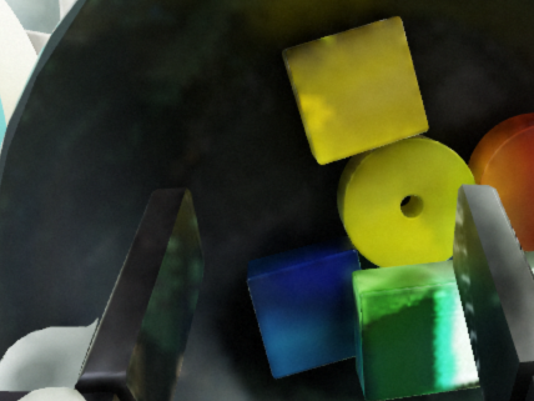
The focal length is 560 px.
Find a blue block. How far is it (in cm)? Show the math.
Position in the image: (320, 276)
Edge pixels: (297, 248), (328, 364)
Span in pixels = √((328 - 297)² + (364 - 248)²) = 120 px
Physical span ≈ 3.2 cm
Depth = focal length · physical span / span in pixels = 560 · 3.2 / 120 = 14.9 cm
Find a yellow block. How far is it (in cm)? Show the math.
Position in the image: (366, 110)
Edge pixels: (298, 108), (415, 73)
Span in pixels = √((415 - 298)² + (108 - 73)²) = 122 px
Physical span ≈ 3.1 cm
Depth = focal length · physical span / span in pixels = 560 · 3.1 / 122 = 14.2 cm
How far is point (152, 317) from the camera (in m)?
0.082
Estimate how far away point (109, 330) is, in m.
0.077
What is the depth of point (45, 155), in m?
0.108
